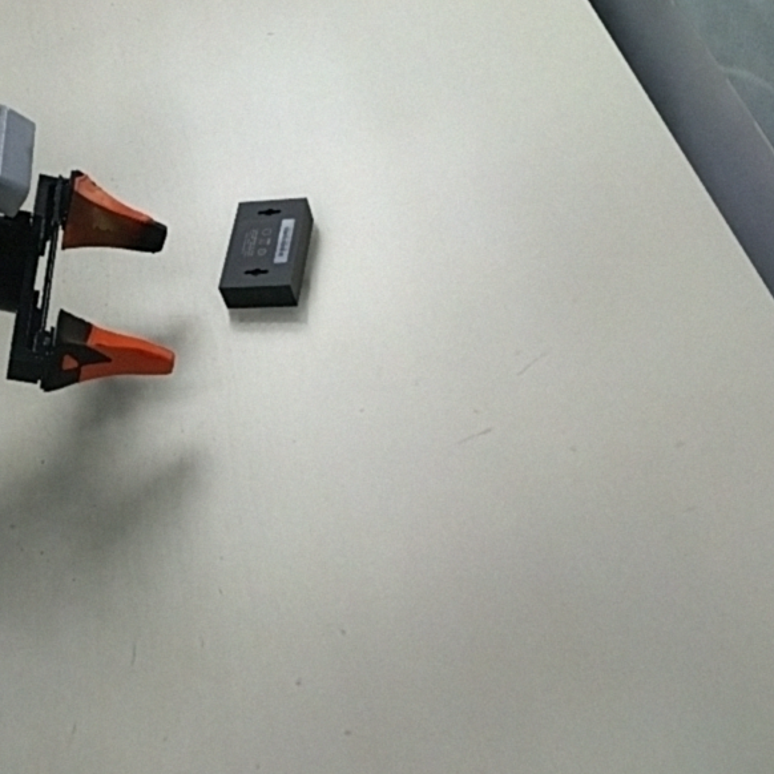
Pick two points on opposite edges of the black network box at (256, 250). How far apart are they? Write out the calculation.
True size ≈ 5.6 cm
Opposite edges: (227, 245), (305, 260)
Size in pixels = √((305 - 227)² + (260 - 245)²) = 79 px
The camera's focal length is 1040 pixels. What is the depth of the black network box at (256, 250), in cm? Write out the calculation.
Depth = focal length · true size / size in pixels = 1040 · 5.6 / 79 = 73.7 cm
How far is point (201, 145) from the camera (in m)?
0.842
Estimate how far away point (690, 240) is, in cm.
66.7
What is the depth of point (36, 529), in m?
0.671
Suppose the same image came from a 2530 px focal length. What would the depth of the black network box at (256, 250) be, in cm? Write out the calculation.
Depth = focal length · true size / size in pixels = 2530 · 5.6 / 79 = 179.3 cm
